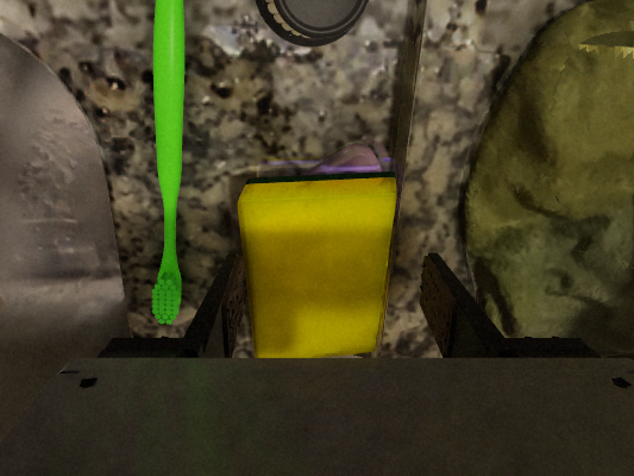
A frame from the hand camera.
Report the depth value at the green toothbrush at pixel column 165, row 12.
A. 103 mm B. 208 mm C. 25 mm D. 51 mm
B.
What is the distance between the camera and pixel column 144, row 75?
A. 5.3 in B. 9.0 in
B.
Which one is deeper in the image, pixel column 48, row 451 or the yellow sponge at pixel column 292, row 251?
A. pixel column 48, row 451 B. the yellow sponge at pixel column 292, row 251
B.
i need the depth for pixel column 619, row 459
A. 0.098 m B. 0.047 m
A.
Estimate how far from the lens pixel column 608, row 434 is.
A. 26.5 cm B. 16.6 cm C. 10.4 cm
C.
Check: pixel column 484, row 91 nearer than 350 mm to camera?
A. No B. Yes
B.
